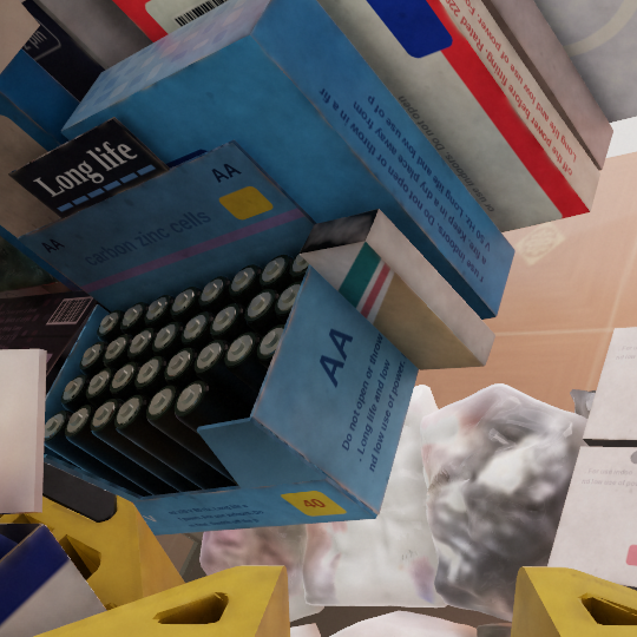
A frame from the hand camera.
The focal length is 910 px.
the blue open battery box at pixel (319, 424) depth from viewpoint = 252 mm.
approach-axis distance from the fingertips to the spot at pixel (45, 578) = 8 mm.
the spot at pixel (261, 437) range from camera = 239 mm.
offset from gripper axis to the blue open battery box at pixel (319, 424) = Left by 20 mm and down by 73 mm.
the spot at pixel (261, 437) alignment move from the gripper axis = Left by 35 mm and down by 69 mm.
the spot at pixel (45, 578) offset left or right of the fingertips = Left by 39 mm.
